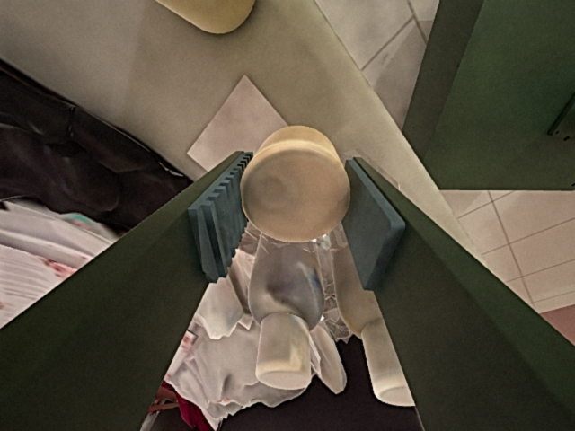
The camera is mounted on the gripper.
Along the viewing direction, how far away is the grey bottle at (285, 266)?
About 129 millimeters
What's the as-the-crow-flies distance from pixel (48, 266) to the grey bottle at (285, 266)?
About 206 millimeters
I need to know: is pixel (254, 327) nearer the camera than pixel (383, 347) is? Write 1 for yes and 0 for no.
0
Is pixel (71, 141) or pixel (442, 180) the nearer one?
Pixel (71, 141)
Does pixel (455, 84) fall at a range of less than 1000 millimeters from the camera? Write 1 for yes and 0 for no.
1
depth check: pixel (281, 265) beyond pixel (48, 266)? Write 1 for yes and 0 for no.
0
Estimate, in the real 3D scene, the distance from pixel (455, 84) to pixel (281, 265).
About 665 millimeters
Calculate the distance from pixel (442, 180) to pixel (71, 141).
About 830 millimeters
